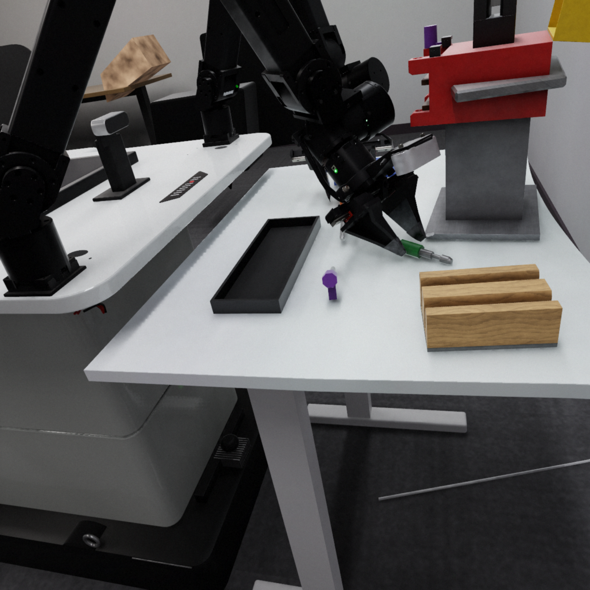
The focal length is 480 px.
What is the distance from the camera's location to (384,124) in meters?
0.615

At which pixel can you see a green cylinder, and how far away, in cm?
(410, 248), 59.6 cm

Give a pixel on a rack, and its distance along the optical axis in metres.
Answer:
(519, 305), 0.410 metres

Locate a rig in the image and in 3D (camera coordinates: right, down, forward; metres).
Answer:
[504,75], at (0.232, -0.243, 0.527)

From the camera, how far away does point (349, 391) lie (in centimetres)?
43.3

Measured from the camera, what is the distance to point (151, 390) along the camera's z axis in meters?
0.897

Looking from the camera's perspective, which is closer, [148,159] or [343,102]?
[343,102]

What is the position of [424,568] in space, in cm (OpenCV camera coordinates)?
(25.4, 53.6, 93.5)

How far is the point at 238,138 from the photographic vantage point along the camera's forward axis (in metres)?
1.040

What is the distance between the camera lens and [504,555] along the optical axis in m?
0.932

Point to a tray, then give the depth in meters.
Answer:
(281, 245), 0.691 meters

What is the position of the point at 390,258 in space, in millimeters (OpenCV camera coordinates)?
(123, -47, 612)

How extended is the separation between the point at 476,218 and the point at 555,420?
798 mm

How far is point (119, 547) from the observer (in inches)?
37.88

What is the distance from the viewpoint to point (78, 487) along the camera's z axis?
980 mm

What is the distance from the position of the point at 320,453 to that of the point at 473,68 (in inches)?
37.76

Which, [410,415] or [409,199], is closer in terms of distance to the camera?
[409,199]

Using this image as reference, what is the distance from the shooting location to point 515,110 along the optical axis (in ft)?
1.776

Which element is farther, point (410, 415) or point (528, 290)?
point (410, 415)

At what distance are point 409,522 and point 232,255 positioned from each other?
0.718 m

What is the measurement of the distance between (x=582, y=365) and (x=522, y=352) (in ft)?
0.152
